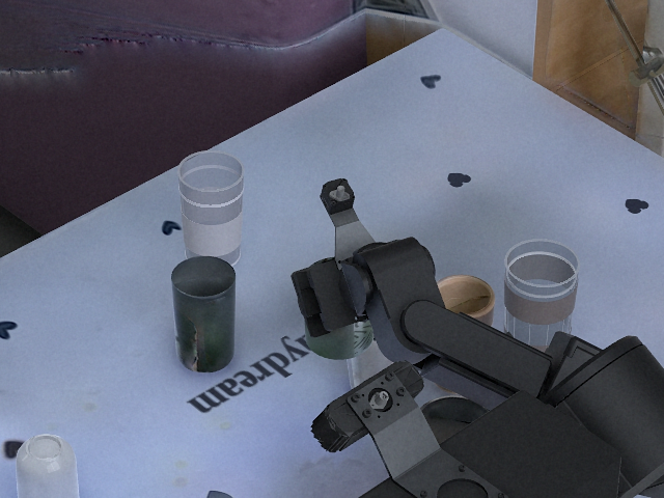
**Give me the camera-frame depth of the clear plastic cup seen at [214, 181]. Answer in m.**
3.11

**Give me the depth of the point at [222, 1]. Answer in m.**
3.60

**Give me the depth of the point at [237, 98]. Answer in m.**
3.67

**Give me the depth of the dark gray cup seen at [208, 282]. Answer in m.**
2.98

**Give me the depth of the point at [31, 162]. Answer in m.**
4.13

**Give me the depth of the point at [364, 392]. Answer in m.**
2.15

